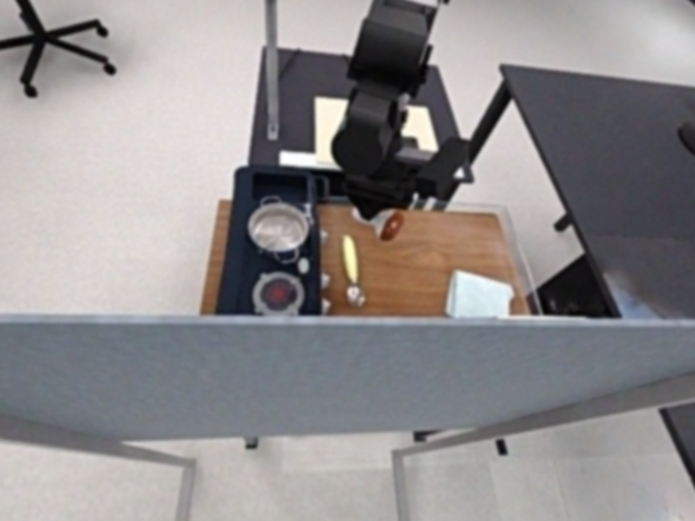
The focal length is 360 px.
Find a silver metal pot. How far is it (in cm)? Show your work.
Pixel: (265, 224)
Edges: (250, 218), (302, 241)
Span in the image = sqrt((302 - 250)**2 + (241 - 218)**2) = 57 px
True span ~ 9.6 cm
Distance = focal length * true span / span in the image = 360 * 9.6 / 57 = 60.6 cm
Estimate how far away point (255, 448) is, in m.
1.064
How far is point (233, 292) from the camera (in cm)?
57.5
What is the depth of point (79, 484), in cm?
98.7
